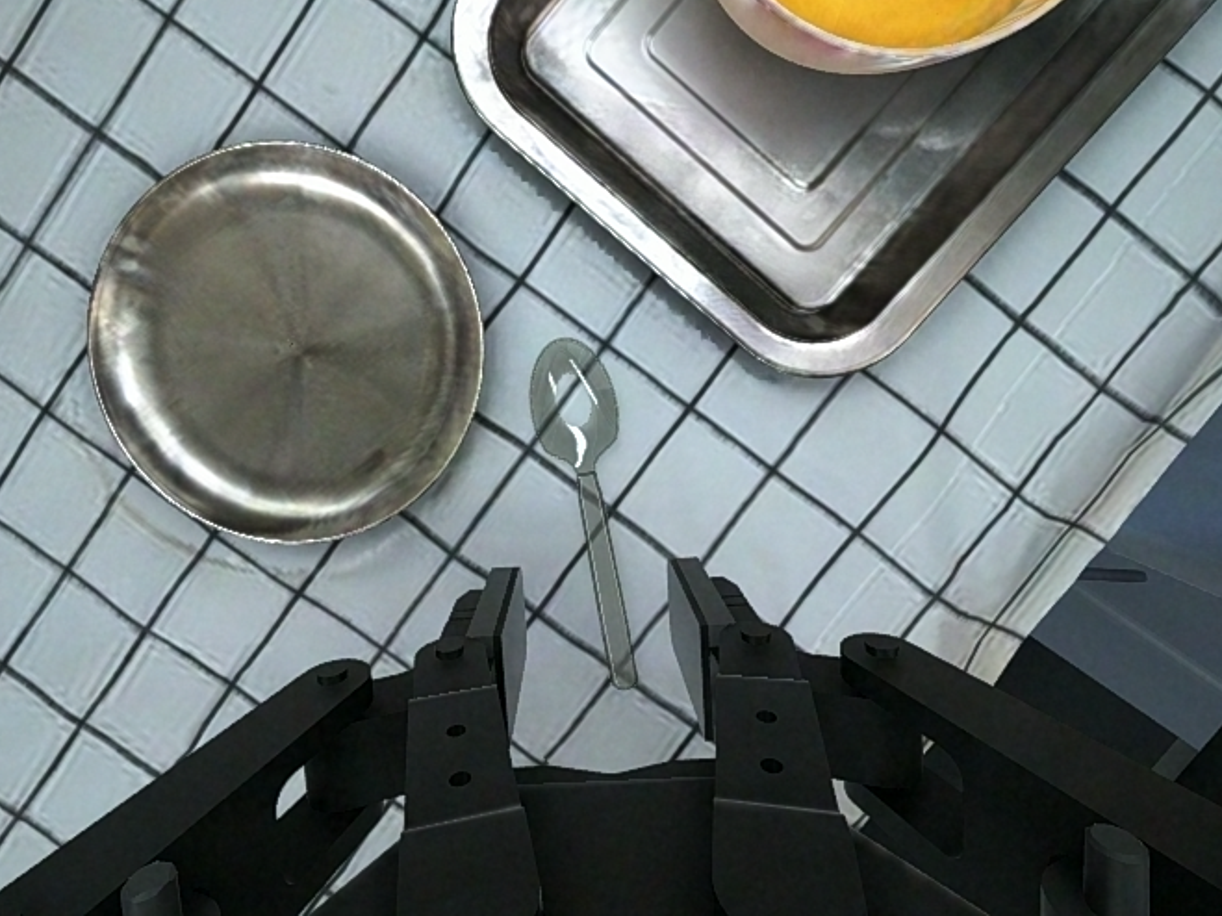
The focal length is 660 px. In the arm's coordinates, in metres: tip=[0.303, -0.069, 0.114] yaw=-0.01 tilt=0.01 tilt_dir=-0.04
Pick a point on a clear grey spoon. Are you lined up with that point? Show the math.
Clear grey spoon: at (553, 360)
Spot straight below the gripper: (586, 505)
Gap right in the picture ≈ -0.009 m
Gap up in the picture ≈ 0.053 m
Picture right, in the arm's axes = (cos(yaw), sin(yaw)) = (cos(-0.01), sin(-0.01)) = (1.000, -0.010)
Picture up, in the arm's axes = (-sin(yaw), cos(yaw)) = (0.010, 1.000)
Move = gap right × picture right + gap up × picture up = -0.009 × (1.000, -0.010) + 0.053 × (0.010, 1.000) = (-0.008, 0.053) m
Goal = tip + move = (0.303, -0.069) + (-0.008, 0.053) = (0.295, -0.016) m
Length of the move = √((-0.008)² + 0.053²) = 0.054 m
Lined up (within 0.02 m)? 0.054 ≥ 0.02, so no
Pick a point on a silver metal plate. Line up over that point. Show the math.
Silver metal plate: at (325, 305)
Spot straight below the gripper: (586, 505)
Gap right in the picture ≈ -0.088 m
Gap up in the picture ≈ 0.078 m
Picture right, in the arm's axes = (cos(yaw), sin(yaw)) = (cos(-0.01), sin(-0.01)) = (1.000, -0.010)
Picture up, in the arm's axes = (-sin(yaw), cos(yaw)) = (0.010, 1.000)
Move = gap right × picture right + gap up × picture up = -0.088 × (1.000, -0.010) + 0.078 × (0.010, 1.000) = (-0.087, 0.079) m
Goal = tip + move = (0.303, -0.069) + (-0.087, 0.079) = (0.216, 0.010) m
Length of the move = √((-0.087)² + 0.079²) = 0.118 m
Lined up to begin with (within 0.02 m)? 0.118 ≥ 0.02, so no
